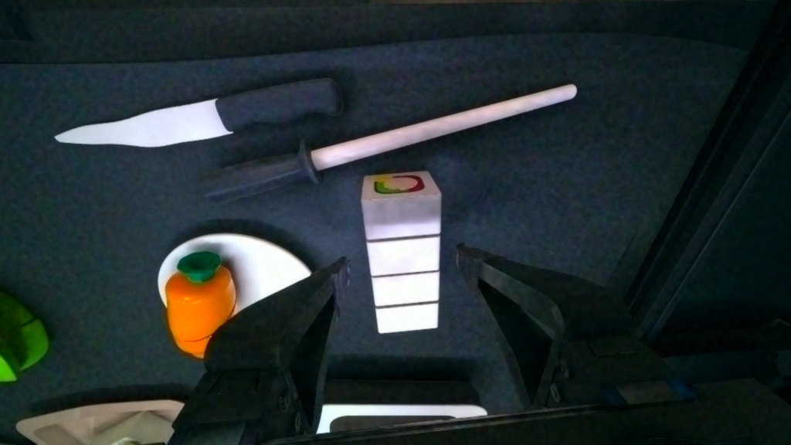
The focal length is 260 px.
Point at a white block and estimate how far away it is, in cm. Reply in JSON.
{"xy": [415, 259], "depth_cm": 13.3}
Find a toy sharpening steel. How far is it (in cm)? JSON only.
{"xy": [249, 172], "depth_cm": 12.4}
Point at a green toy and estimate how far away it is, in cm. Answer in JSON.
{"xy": [18, 341], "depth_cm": 17.1}
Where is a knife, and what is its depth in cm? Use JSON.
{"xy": [270, 101], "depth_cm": 11.8}
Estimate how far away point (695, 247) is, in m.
0.17
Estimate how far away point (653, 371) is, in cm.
6.2
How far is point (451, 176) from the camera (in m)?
0.15
